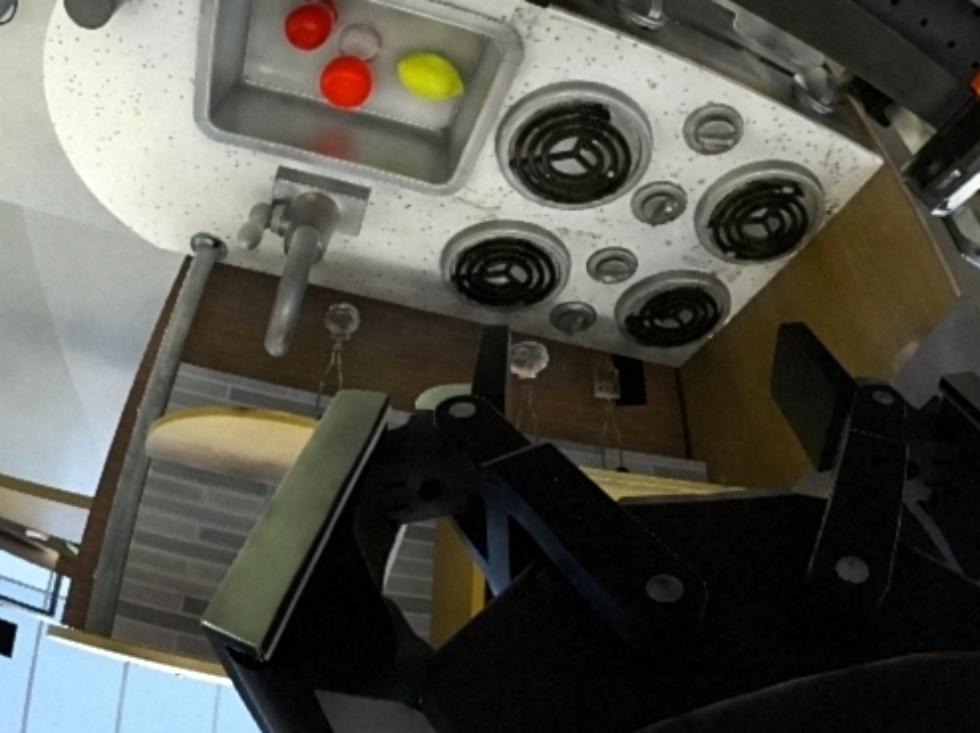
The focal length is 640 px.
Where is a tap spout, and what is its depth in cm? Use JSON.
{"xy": [293, 289], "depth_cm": 41.8}
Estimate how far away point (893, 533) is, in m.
0.074
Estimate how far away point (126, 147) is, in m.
0.524
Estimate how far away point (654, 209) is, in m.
0.573
